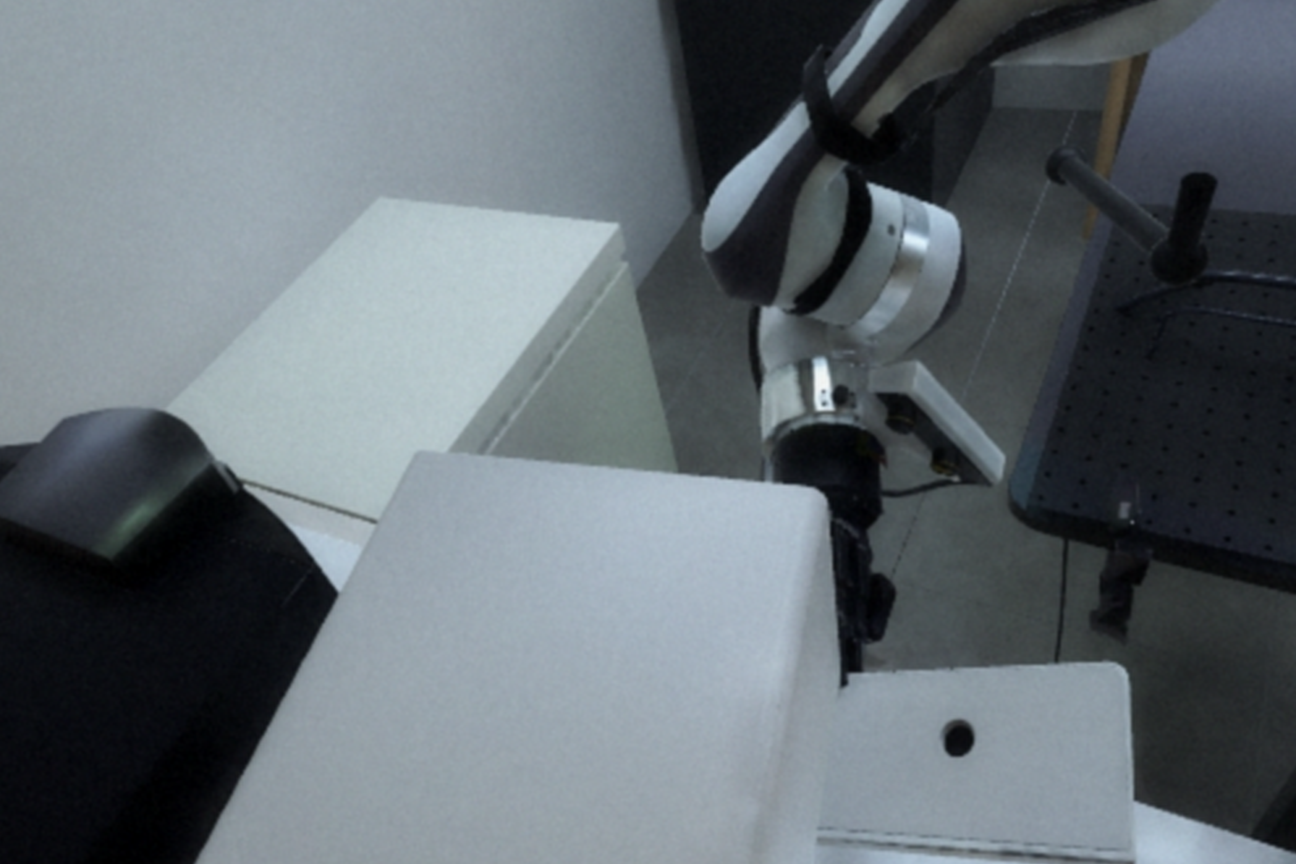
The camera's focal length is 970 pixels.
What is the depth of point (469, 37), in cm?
175.2
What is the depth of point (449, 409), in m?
1.228
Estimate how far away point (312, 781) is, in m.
0.314
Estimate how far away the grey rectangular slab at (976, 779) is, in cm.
51.1
